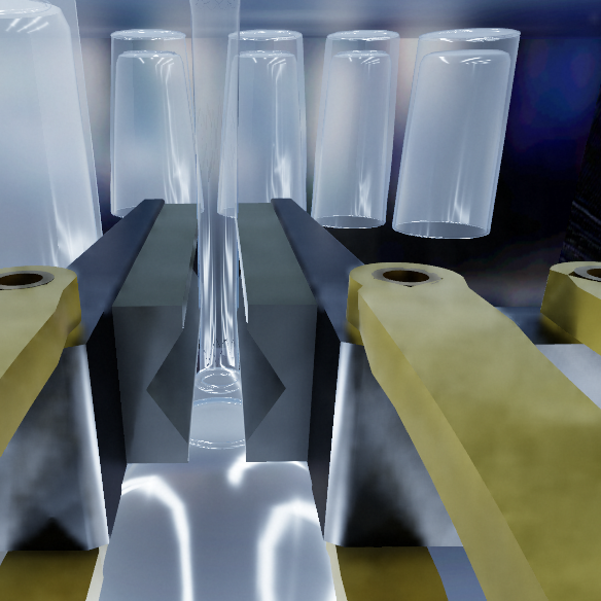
Comparing pixel x=116, y=393 with pixel x=155, y=218, the object at greater depth is pixel x=155, y=218.
The camera sees pixel x=355, y=310 at a depth of 5.4 cm.
The distance from the camera to pixel x=293, y=297 is 6.7 cm.
By my estimate, pixel x=261, y=404 is 7.2 cm from the camera.
Between pixel x=175, y=360 and pixel x=312, y=219, the one lying at greater depth is pixel x=312, y=219.
Pixel x=155, y=218 and pixel x=293, y=297 are 5.0 cm apart.
